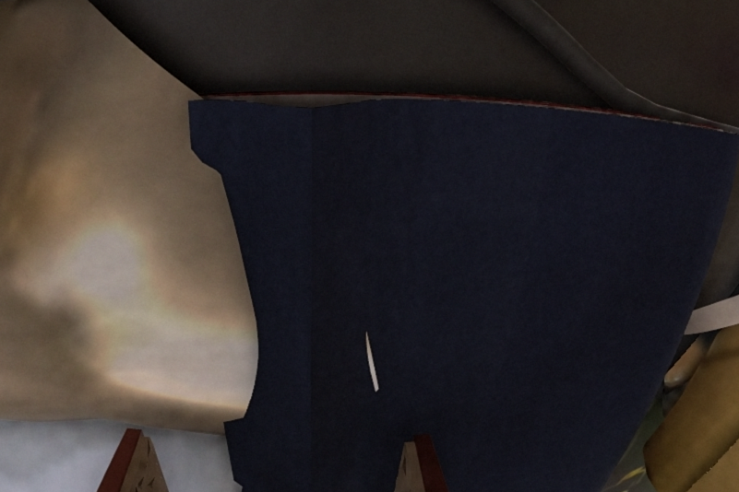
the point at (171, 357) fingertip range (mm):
35
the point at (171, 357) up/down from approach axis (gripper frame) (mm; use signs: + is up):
+26
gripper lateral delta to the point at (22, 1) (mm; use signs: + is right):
-47
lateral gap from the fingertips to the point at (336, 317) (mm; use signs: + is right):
+12
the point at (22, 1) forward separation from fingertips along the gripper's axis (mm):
17
